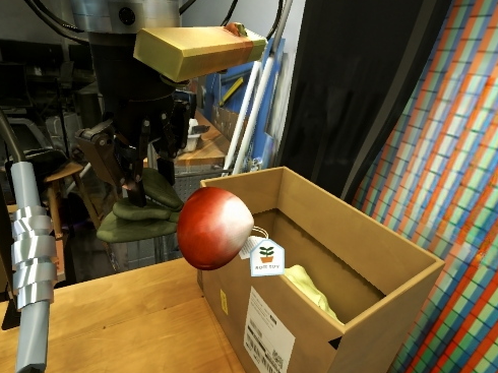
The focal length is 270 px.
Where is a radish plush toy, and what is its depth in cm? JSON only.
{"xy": [222, 233], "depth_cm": 24.1}
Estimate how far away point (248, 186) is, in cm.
68.0
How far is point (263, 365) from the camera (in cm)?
44.8
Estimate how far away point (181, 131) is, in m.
0.331
